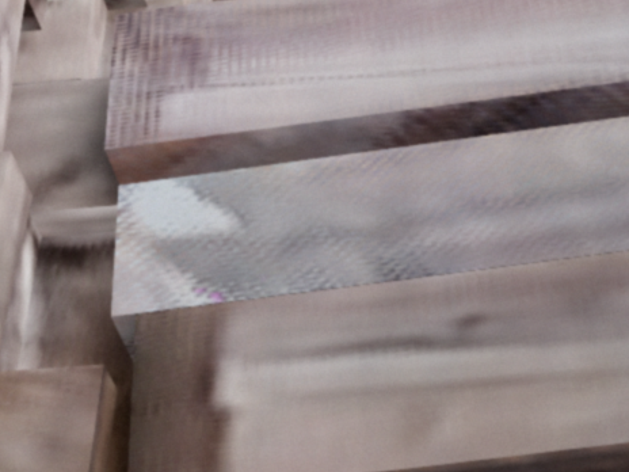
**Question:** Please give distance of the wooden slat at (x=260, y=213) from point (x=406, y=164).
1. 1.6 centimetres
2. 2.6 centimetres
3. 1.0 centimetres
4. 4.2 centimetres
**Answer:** 4. 4.2 centimetres

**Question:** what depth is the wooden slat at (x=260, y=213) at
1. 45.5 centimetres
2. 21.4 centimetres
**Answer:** 1. 45.5 centimetres

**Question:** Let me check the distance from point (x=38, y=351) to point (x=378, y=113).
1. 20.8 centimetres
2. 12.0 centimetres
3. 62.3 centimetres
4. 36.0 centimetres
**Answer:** 2. 12.0 centimetres

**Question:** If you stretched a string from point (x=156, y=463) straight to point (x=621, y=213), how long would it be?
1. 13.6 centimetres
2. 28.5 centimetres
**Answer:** 1. 13.6 centimetres

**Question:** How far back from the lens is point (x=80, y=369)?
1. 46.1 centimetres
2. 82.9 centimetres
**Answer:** 1. 46.1 centimetres

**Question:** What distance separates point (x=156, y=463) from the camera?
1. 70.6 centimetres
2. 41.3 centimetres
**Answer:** 2. 41.3 centimetres

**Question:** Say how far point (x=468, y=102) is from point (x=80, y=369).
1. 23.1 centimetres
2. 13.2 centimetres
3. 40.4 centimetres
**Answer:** 2. 13.2 centimetres

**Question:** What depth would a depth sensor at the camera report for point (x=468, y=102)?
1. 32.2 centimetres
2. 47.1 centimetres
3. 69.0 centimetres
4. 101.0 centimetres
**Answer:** 2. 47.1 centimetres

